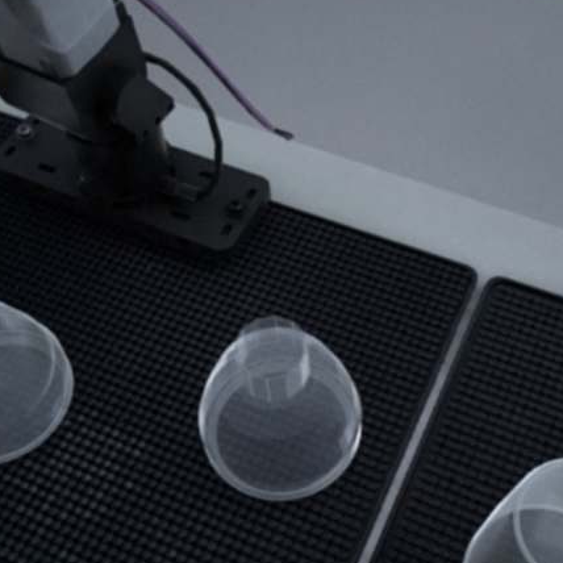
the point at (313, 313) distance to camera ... 0.575 meters.
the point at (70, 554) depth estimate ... 0.493 meters.
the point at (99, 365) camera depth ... 0.565 meters.
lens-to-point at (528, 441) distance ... 0.515 meters.
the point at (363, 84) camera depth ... 1.865 meters.
